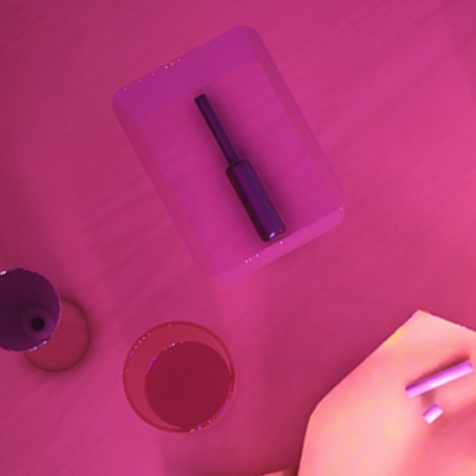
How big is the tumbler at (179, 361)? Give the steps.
Actual size ≈ 6.8 cm
Edge pixels: (179, 320), (179, 433)
Size in pixels = 433 - 320 = 113 px
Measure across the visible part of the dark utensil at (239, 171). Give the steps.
Actual size ≈ 10.4 cm
Edge pixels: (198, 95), (276, 238)
Size in pixels = √((276 - 198)² + (238 - 95)²) = 163 px
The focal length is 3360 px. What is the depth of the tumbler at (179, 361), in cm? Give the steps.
Depth = focal length · actual size / size in pixels = 3360 · 6.8 / 113 = 202.2 cm
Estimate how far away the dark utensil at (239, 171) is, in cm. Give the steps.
Depth = focal length · actual size / size in pixels = 3360 · 10.4 / 163 = 214.4 cm
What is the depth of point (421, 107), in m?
2.12
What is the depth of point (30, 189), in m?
2.11
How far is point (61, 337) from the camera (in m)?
2.06
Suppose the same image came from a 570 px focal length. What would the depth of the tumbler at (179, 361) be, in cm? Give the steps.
Depth = focal length · actual size / size in pixels = 570 · 6.8 / 113 = 34.3 cm
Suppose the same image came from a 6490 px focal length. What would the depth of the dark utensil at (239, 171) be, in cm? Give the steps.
Depth = focal length · actual size / size in pixels = 6490 · 10.4 / 163 = 414.1 cm
